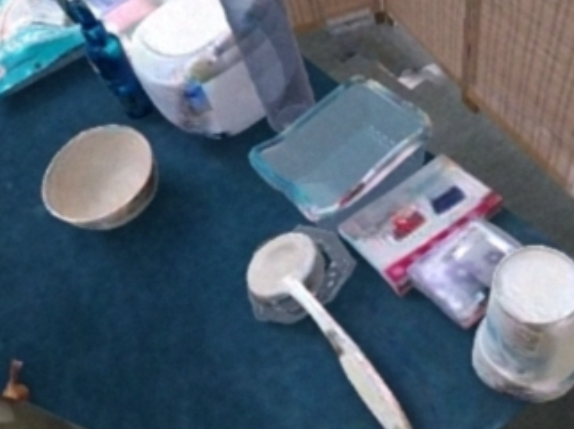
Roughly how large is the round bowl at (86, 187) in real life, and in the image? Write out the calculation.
Physical span ≈ 12.0 cm
Edges: (45, 177), (158, 177)
Span in the image = 158 - 45 = 113 px
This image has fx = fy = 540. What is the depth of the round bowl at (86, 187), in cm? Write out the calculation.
Distance = focal length * physical span / span in the image = 540 * 12.0 / 113 = 57.3 cm
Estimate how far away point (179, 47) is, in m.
0.522
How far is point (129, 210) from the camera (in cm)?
53.4
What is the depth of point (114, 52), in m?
0.588
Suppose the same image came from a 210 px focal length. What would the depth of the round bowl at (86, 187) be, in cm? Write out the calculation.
Distance = focal length * physical span / span in the image = 210 * 12.0 / 113 = 22.3 cm
